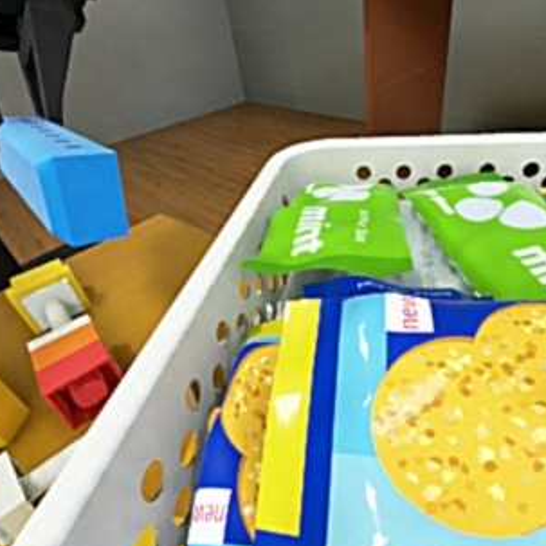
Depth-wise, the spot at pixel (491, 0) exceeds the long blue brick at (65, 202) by 116.1 cm.
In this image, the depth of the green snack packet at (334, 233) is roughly 12.5 cm.
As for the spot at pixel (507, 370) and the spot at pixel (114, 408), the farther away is the spot at pixel (114, 408).
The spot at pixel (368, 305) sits 7.3 cm from the camera.
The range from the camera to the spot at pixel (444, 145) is 18.0 cm.
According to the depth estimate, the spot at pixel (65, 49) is 20.7 cm from the camera.
